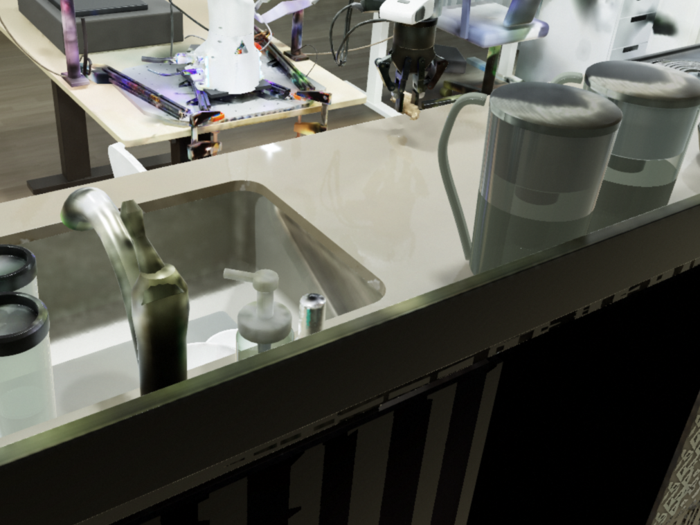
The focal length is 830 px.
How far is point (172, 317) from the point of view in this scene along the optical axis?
0.816 meters

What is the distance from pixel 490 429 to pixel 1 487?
68.8 centimetres

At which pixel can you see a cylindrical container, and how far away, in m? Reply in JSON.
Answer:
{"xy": [7, 353], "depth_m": 0.934}

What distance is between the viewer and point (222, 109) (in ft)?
6.747

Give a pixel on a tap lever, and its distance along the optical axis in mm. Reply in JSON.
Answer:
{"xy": [147, 255], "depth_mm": 808}

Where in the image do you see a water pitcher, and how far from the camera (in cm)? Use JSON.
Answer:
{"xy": [536, 200], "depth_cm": 105.3}

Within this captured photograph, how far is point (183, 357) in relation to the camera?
0.862 m

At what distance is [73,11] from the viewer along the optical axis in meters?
2.036

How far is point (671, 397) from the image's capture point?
1519 mm

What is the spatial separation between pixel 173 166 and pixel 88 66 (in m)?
0.939

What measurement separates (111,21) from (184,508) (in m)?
1.798

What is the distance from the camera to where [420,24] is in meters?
1.441

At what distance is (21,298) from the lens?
0.997m

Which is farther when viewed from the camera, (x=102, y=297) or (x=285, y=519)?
(x=102, y=297)

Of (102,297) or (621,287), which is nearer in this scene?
(621,287)

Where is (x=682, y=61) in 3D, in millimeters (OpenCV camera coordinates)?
(804, -485, 2033)

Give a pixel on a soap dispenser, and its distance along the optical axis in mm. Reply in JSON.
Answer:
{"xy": [256, 316], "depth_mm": 861}

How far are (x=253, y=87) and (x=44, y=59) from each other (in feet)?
2.058

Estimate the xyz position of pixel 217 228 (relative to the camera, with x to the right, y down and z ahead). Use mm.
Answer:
(-228, -59, 1431)

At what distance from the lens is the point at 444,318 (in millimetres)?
950

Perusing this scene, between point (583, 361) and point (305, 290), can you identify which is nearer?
point (583, 361)
